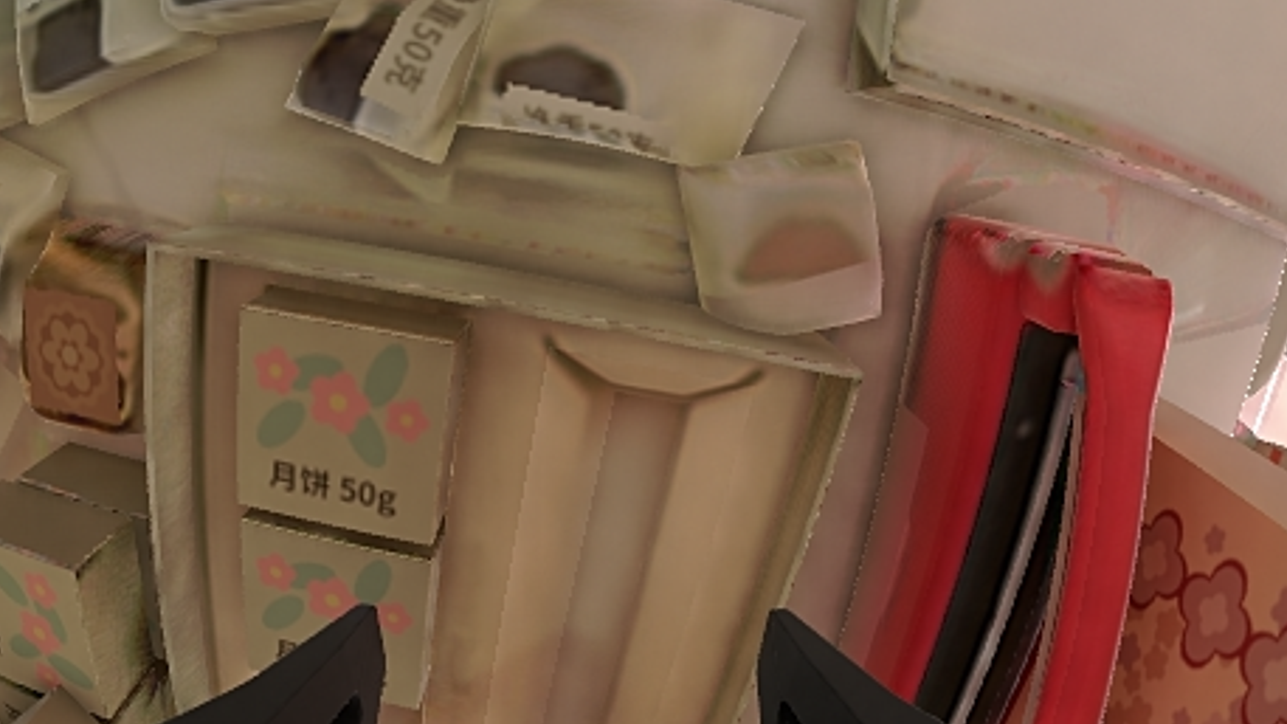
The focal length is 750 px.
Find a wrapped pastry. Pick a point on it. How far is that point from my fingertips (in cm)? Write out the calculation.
Where the fingertips would meet: pixel (569, 642), depth ≈ 11.3 cm
Wrapped pastry: pixel (787, 229), depth ≈ 27.5 cm
Forward = object depth − fingertip depth = 27.5 − 11.3 = 16.2 cm
Right of the fingertips ≈ 7.8 cm
Down from the fingertips ≈ -9.8 cm
Total distance = √(forward² + right² + down²) = √(16.2² + 7.8² + (-9.8)²) = 20.5 cm
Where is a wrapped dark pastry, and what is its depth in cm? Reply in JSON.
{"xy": [725, 63], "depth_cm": 27.9}
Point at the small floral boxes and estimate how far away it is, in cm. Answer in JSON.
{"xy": [319, 364], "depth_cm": 27.2}
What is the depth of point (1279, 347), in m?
0.628
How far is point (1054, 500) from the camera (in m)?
0.260
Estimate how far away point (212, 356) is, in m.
0.298
